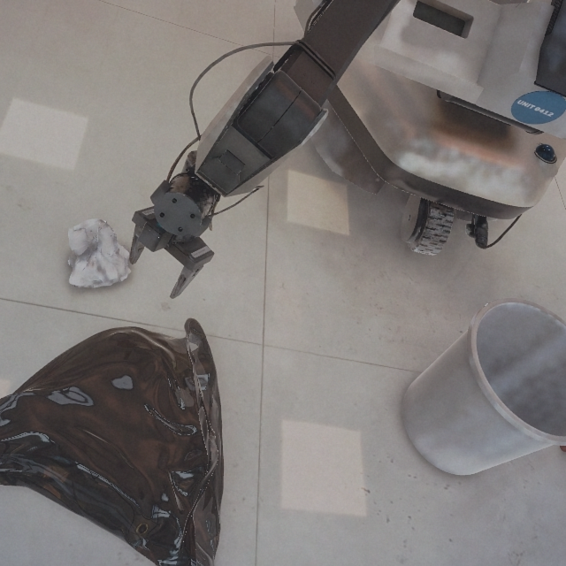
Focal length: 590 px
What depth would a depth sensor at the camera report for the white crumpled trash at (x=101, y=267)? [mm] Somewhere near 937 mm.
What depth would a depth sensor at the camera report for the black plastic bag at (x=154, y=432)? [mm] Somewhere near 813 mm.
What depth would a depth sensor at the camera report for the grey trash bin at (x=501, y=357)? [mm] Somewhere near 1019 mm.
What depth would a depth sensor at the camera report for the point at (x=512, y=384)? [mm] Somewhere near 1028 mm.
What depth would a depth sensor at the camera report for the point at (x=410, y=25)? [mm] Somewhere near 851 mm.
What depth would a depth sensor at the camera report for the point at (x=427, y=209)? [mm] Somewhere near 1156 mm.
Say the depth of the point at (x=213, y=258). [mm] About 1064 mm.
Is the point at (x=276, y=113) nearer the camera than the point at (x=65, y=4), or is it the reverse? It looks like the point at (x=276, y=113) is nearer.
